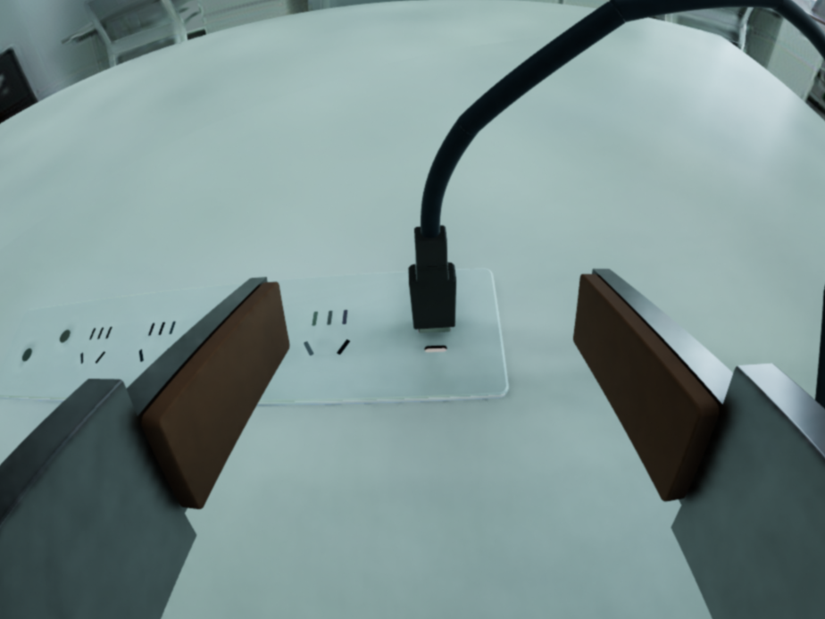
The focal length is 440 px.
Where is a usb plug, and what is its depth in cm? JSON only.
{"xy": [431, 268], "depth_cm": 13.5}
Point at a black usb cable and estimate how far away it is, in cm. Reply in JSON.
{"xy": [549, 54], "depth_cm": 7.2}
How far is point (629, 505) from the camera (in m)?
0.130
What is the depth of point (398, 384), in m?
0.155
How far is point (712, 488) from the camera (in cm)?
4.2
